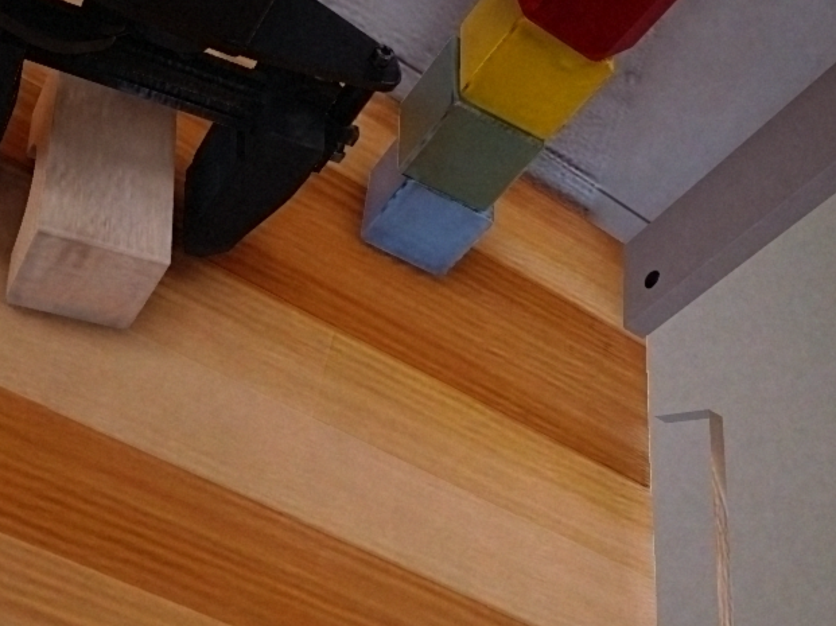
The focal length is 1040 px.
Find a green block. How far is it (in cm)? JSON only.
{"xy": [469, 166], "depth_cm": 28.4}
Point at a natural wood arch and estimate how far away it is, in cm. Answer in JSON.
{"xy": [81, 268], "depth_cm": 22.8}
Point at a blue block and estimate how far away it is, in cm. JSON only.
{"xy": [438, 226], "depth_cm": 30.3}
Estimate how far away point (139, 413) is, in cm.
24.1
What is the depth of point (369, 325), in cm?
29.4
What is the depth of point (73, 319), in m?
0.24
